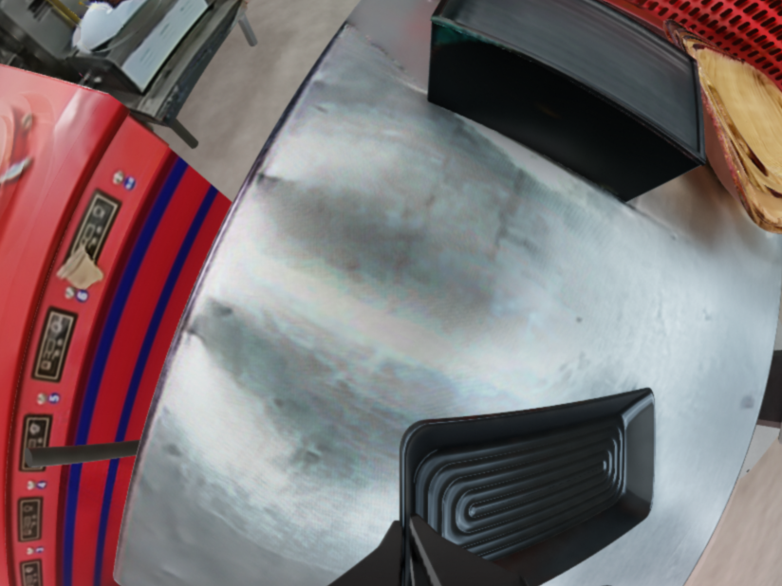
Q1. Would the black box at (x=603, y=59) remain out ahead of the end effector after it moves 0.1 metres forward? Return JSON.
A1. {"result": false}

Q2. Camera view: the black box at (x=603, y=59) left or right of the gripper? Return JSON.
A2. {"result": "right"}

